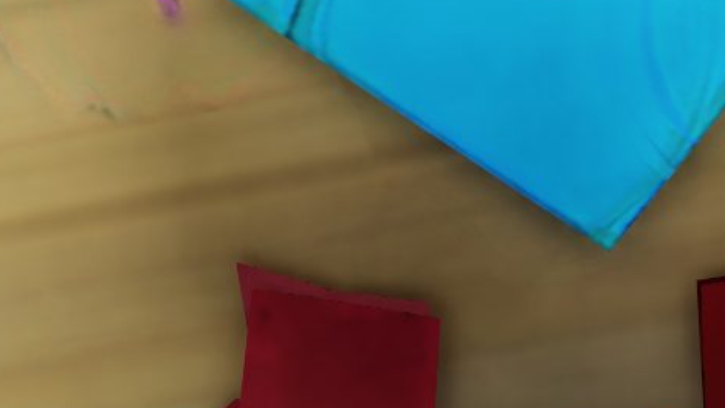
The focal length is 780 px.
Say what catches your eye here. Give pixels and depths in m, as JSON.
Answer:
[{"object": "red scrap", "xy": [298, 399], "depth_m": 0.164}]

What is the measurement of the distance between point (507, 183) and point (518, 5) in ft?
0.109

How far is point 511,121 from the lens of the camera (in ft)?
0.474

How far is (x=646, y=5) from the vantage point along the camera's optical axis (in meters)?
0.138

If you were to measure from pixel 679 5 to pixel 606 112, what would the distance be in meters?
0.023

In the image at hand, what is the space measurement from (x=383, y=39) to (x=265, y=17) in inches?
0.85

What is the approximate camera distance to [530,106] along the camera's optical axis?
14.3 cm

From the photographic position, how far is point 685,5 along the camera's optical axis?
137 mm

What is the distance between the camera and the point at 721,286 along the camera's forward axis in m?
0.154

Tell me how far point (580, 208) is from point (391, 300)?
0.138 ft

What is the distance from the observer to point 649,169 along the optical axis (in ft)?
0.479

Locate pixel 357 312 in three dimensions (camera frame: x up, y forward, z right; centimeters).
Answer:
(-2.2, 15.9, -0.1)

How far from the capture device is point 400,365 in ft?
0.529

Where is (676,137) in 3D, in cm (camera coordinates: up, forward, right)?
(1.3, 14.4, 5.9)

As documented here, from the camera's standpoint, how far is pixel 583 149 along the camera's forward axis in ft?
0.477
